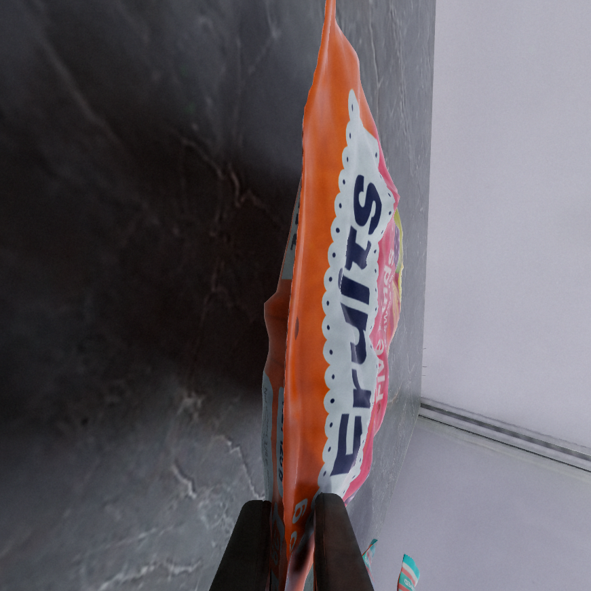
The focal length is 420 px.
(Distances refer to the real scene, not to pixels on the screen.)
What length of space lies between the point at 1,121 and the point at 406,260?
33.1cm

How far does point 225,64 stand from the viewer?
0.116 meters

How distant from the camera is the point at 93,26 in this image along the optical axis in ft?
0.267

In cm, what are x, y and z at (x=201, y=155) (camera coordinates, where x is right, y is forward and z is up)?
(-2.6, 11.5, 3.9)

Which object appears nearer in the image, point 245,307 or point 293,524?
point 293,524

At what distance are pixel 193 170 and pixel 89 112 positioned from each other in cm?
3.3

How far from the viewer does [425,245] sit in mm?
434

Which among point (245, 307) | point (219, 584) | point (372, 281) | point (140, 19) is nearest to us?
point (219, 584)

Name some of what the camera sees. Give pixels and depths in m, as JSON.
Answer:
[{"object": "orange snack bag", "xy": [323, 329], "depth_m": 0.091}]

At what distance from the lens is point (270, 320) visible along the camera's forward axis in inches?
3.56

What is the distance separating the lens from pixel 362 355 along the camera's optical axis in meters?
0.109

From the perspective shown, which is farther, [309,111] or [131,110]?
[131,110]

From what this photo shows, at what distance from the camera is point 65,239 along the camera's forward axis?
86 millimetres

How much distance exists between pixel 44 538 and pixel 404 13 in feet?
0.920

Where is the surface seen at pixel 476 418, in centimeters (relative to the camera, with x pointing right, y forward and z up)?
(30.1, 70.5, -20.4)

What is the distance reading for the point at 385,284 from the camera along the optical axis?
13.0cm

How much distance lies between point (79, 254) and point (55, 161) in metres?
0.019

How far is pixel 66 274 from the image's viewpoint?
3.47 inches
